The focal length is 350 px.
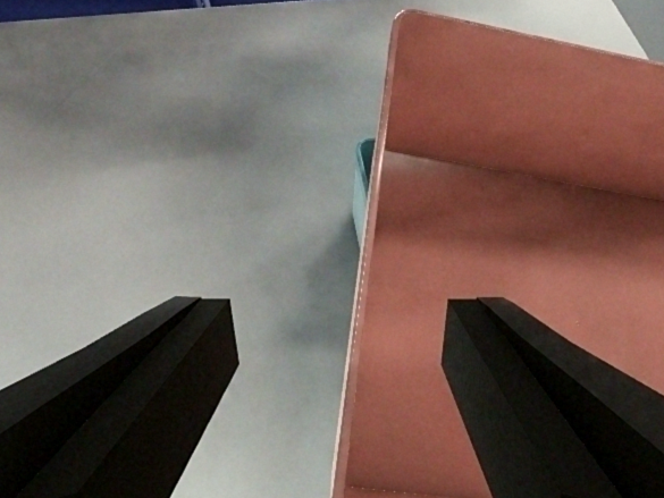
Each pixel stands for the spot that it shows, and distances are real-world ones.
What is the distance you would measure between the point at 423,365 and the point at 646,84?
19.8 cm

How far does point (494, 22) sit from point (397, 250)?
415 mm

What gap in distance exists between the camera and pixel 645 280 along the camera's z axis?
0.771 ft

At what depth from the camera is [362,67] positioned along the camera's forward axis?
416 mm

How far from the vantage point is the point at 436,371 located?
0.208 meters

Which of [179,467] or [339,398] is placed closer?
[179,467]

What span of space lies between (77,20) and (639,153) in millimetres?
551

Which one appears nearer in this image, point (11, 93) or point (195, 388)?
point (195, 388)

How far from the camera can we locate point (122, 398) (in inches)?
2.06

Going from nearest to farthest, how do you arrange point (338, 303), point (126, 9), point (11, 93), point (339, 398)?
point (339, 398)
point (338, 303)
point (11, 93)
point (126, 9)

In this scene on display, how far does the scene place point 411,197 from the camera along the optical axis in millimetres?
246

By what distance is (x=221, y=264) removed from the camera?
32.9 cm

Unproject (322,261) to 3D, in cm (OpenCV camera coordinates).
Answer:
(-0.7, 1.3, 33.5)

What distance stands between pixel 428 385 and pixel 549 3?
1.852ft

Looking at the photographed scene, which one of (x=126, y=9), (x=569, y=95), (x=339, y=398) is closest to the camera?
(x=569, y=95)

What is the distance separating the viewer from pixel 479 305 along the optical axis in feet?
0.242

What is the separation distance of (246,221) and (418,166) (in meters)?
0.174

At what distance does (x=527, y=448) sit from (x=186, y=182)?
364mm

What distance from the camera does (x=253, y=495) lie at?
271 millimetres

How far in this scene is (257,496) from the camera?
0.271 m

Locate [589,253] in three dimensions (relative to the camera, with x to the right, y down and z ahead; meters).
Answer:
(0.187, 0.004, 0.240)

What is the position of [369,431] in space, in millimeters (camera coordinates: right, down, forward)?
(22, 104, 196)

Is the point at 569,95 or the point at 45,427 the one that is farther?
the point at 569,95
